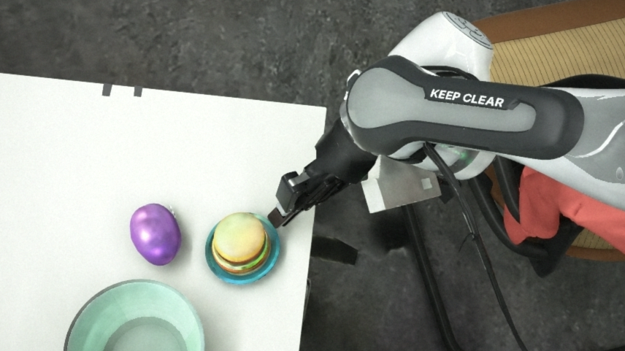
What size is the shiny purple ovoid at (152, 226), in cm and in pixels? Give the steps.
Actual size ~ 7.9 cm
Opposite edges: (144, 205), (167, 264)
Apparent size = sqrt((167 - 144)**2 + (264 - 205)**2) = 63 px
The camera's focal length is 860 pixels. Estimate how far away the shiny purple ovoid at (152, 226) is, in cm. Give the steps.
Depth = focal length * actual size / apparent size = 860 * 7.9 / 63 = 107.8 cm
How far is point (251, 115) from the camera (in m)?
1.20
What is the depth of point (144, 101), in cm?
121.5
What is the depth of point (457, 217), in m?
1.96
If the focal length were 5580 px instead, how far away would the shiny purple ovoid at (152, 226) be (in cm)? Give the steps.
Depth = focal length * actual size / apparent size = 5580 * 7.9 / 63 = 699.7 cm
